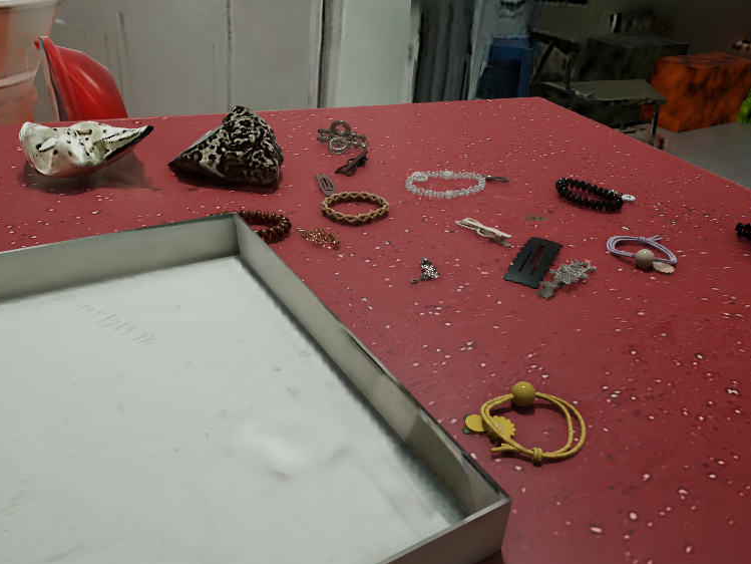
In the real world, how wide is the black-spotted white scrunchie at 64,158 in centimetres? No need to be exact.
5 cm.
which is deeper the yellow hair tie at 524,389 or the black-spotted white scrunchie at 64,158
The black-spotted white scrunchie.
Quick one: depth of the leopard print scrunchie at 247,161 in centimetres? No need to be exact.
57 cm.
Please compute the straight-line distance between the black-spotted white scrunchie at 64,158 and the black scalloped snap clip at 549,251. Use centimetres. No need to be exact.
40 cm.
